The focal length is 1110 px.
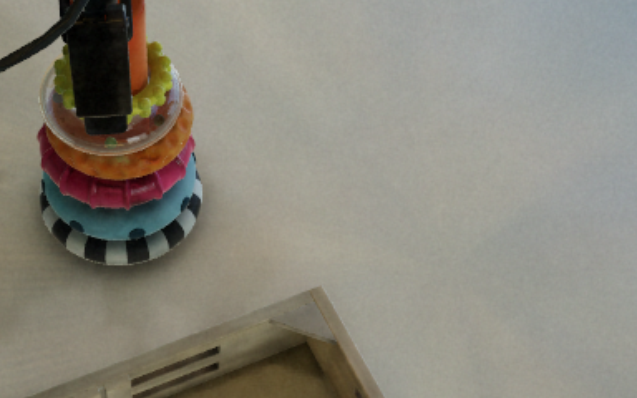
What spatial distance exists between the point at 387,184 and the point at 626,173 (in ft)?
0.563

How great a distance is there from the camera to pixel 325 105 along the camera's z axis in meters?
0.805

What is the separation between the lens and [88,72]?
51.0 cm

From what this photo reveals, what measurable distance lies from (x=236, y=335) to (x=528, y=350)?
19.3 cm

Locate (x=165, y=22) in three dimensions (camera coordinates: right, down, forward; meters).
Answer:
(-0.116, -0.134, 0.835)

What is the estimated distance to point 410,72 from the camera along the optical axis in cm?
83.1

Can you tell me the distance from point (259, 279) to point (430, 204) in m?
0.133

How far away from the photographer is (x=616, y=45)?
868 mm

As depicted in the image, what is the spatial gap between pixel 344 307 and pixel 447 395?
84 millimetres

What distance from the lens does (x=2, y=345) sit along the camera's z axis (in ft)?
2.197

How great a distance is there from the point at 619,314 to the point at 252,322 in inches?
9.82

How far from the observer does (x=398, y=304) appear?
2.350 feet

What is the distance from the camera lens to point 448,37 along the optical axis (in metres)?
0.855

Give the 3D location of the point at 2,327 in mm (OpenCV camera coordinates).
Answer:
(-195, 79, 677)

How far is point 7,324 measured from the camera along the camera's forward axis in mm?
678

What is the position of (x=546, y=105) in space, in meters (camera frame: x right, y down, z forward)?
(0.167, -0.069, 0.826)

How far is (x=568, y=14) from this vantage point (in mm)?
883

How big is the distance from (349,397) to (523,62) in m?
0.326
